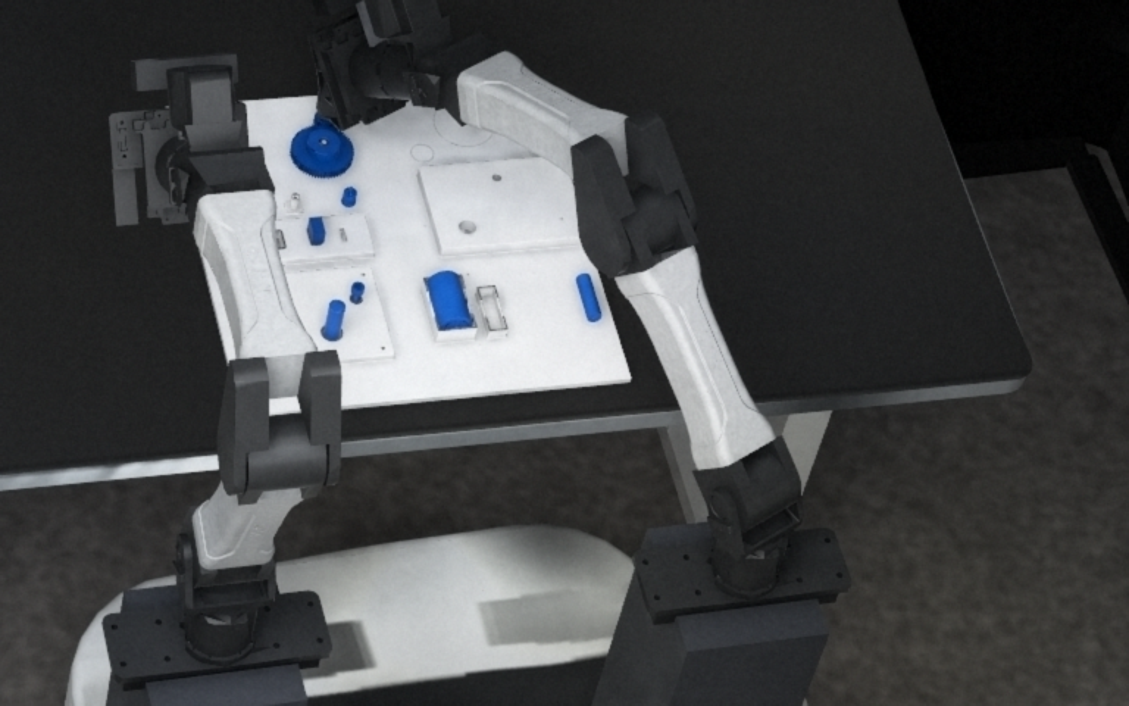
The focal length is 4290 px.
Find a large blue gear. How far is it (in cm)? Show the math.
Position in the image: (315, 161)
Opposite edges: (291, 148), (354, 155)
Apparent size = sqrt((354 - 291)^2 + (155 - 148)^2) = 63 px
Real size ≈ 6.2 cm
Depth = focal length * real size / apparent size = 4290 * 6.2 / 63 = 422.2 cm
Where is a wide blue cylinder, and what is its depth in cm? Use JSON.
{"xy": [441, 296], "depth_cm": 410.6}
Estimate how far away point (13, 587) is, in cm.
479.1
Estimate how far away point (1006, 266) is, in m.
5.338
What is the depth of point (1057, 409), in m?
5.210
